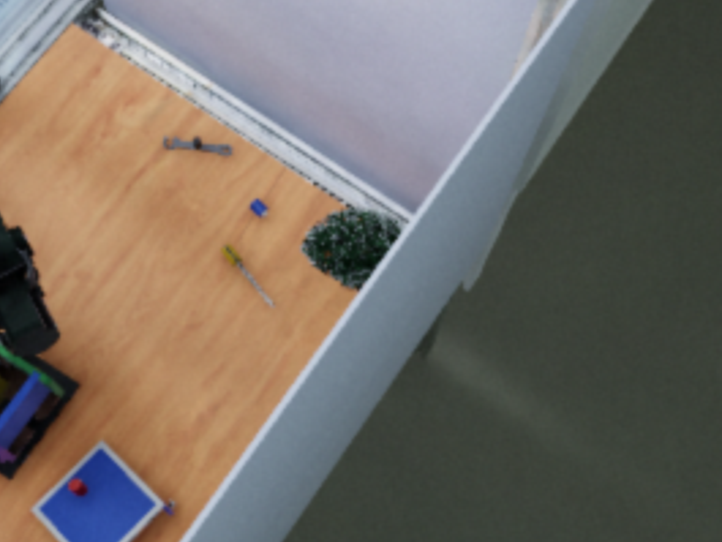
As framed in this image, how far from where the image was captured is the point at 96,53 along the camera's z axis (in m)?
2.039

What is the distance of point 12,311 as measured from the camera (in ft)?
4.944

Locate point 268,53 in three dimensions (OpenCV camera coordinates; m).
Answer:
(-0.135, -0.317, 1.830)

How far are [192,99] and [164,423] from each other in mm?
521

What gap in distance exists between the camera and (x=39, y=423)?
187.1cm

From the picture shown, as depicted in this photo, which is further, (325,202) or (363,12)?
(325,202)

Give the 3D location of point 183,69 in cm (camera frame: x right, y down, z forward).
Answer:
(-29.1, -33.2, 208.0)

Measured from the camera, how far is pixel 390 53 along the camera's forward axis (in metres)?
1.566

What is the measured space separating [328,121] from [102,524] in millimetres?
662

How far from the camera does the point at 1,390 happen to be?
1.847 metres

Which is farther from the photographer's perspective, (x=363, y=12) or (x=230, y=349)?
(x=230, y=349)

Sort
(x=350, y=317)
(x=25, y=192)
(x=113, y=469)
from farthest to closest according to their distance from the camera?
1. (x=25, y=192)
2. (x=113, y=469)
3. (x=350, y=317)

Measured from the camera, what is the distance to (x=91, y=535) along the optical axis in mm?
1806

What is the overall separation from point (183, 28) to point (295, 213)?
0.337 metres

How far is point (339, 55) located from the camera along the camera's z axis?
167.6 cm

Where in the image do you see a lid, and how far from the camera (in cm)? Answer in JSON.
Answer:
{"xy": [80, 513], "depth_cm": 182.4}

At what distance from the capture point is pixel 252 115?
6.763 ft

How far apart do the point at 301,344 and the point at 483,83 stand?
1.983 ft
